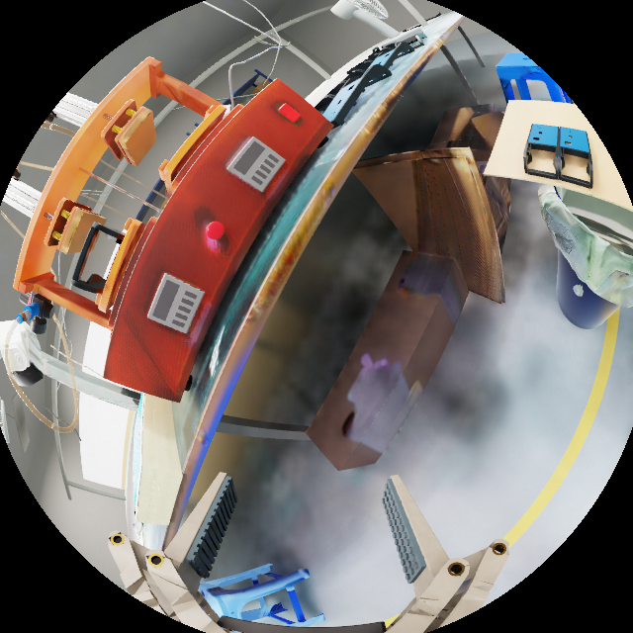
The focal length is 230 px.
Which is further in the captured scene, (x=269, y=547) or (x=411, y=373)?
(x=269, y=547)

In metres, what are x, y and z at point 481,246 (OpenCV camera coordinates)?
(0.418, -0.177, 0.464)

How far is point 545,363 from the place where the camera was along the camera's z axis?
1.440ft

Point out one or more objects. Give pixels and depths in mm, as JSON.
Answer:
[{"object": "orange press machine", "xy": [221, 214], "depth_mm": 224}, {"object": "blue plastic stool", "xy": [302, 574], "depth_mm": 592}, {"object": "brown cardboard", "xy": [440, 203], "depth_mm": 438}]

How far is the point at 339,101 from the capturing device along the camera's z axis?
264mm

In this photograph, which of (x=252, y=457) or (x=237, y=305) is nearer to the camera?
(x=237, y=305)

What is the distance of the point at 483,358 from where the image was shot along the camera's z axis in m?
0.608

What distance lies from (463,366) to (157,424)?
0.823 metres

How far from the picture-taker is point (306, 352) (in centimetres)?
125.9

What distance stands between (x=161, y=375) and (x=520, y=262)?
1.026 meters

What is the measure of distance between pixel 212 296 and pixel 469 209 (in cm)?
51.4

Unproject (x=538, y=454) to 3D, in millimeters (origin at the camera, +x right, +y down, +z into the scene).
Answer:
(633, 393, 350)

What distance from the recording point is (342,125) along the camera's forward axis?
0.852ft

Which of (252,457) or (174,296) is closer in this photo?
(174,296)

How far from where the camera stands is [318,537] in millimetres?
700

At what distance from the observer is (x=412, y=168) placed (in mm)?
393

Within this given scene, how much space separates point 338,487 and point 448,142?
143.7cm

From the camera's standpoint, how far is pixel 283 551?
762 mm
